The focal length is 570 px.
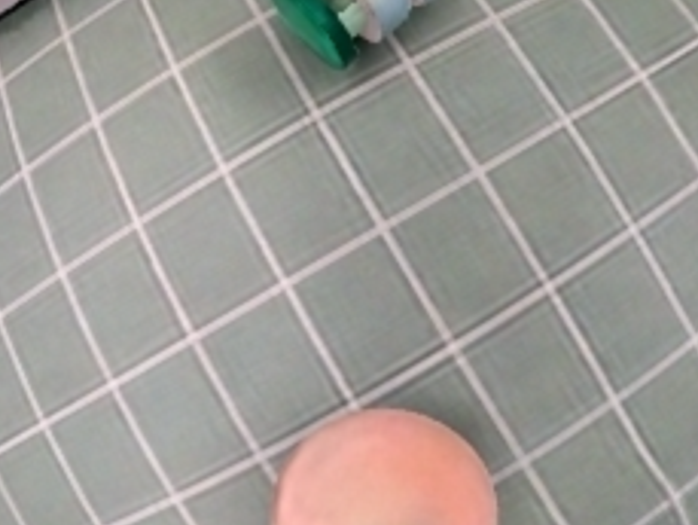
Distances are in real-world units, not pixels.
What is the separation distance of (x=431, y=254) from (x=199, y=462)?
0.111 m

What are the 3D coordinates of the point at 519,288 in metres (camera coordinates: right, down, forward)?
(0.058, 0.009, 0.186)

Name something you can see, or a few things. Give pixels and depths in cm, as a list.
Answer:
- pale pink ball (349, 514): 12.6 cm

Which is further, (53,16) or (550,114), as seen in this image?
(53,16)

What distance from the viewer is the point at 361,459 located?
0.440 feet

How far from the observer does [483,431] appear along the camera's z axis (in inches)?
7.21

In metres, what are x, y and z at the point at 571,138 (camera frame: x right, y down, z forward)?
(0.080, -0.044, 0.188)

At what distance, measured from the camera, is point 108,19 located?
0.689 feet

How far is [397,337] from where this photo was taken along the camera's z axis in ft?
0.618

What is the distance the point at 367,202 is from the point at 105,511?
15.6 cm

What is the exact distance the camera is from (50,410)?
19.8 centimetres

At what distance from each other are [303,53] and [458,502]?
6.30 inches

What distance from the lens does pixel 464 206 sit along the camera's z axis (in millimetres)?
190

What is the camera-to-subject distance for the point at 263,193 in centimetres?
19.7

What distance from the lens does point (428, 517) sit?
0.409 feet

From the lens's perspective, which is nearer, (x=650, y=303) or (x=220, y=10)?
(x=650, y=303)

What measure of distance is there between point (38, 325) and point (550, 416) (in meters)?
0.194
